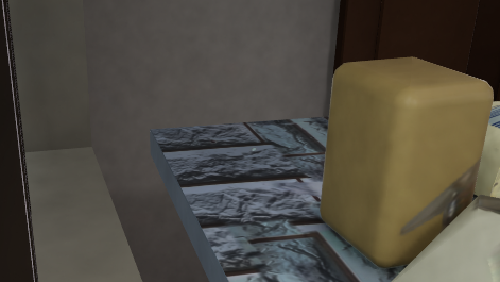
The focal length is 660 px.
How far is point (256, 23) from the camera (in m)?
1.613
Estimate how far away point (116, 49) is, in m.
1.556
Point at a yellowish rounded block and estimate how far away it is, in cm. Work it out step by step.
Location: (382, 182)
Edge pixels: (376, 265), (419, 58)
Size in pixels = √((419 − 376)² + (265 − 58)²) = 211 px
Real size ≈ 14.7 cm
Depth = focal length × real size / size in pixels = 660 × 14.7 / 211 = 46.0 cm
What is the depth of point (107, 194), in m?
0.716
